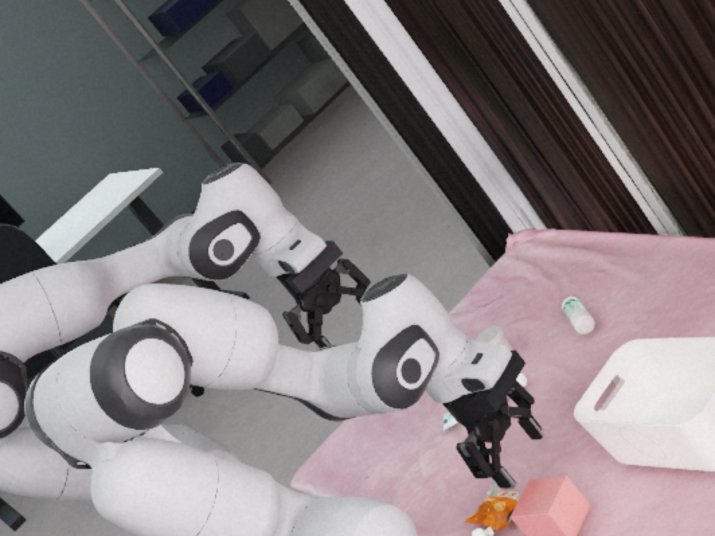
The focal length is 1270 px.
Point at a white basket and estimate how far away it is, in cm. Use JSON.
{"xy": [695, 379], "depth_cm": 185.7}
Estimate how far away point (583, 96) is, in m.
2.18
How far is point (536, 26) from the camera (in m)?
2.12
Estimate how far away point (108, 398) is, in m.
1.24
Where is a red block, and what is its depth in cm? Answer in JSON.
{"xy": [555, 515], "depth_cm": 177.8}
